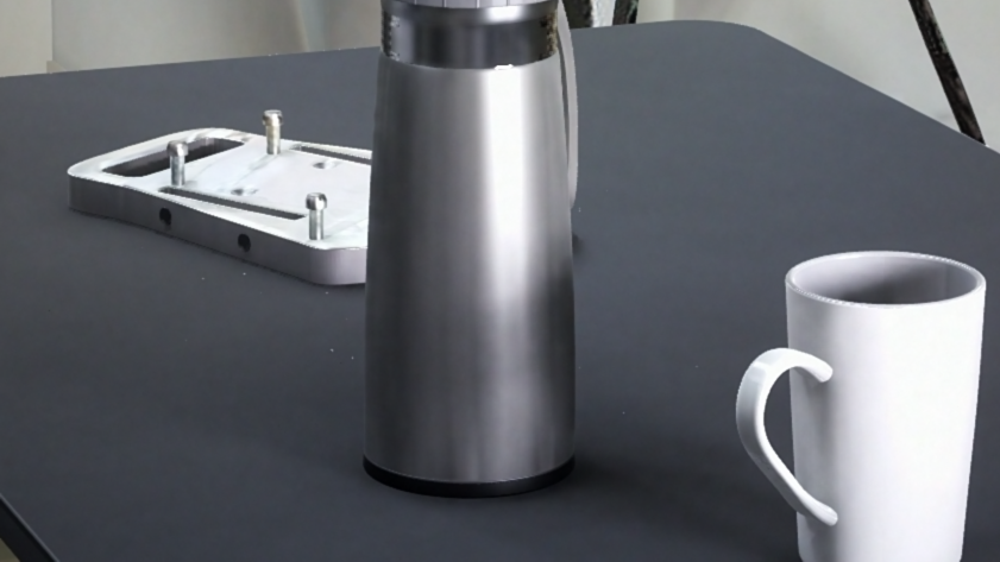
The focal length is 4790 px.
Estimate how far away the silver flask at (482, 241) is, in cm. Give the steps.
Real size: about 9.1 cm
Endpoints: (367, 240), (571, 242)
Apparent size = sqrt((571 - 367)^2 + (242 - 240)^2) = 204 px
Depth = focal length * real size / apparent size = 4790 * 9.1 / 204 = 213.7 cm
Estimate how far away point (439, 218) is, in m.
2.099
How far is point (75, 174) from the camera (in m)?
2.580
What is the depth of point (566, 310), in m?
2.136
